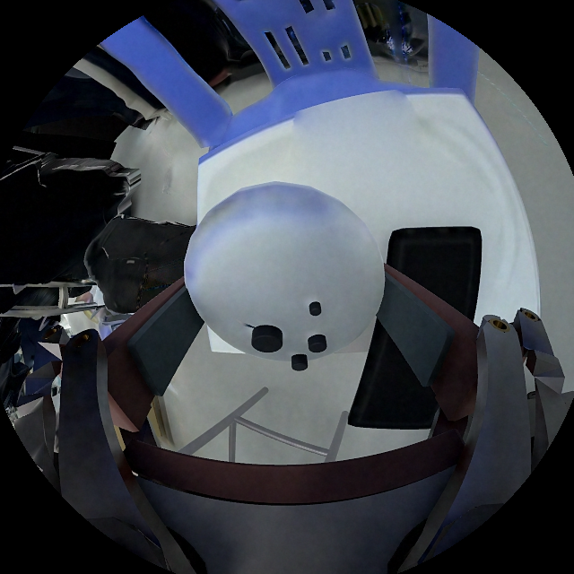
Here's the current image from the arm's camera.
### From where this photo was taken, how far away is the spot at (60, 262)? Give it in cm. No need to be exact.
around 40 centimeters

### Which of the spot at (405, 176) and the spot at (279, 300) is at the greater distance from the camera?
the spot at (405, 176)

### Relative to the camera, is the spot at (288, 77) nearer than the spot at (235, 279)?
no

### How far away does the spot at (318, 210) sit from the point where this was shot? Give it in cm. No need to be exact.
around 5 centimeters

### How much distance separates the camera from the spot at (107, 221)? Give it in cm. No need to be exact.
around 53 centimeters

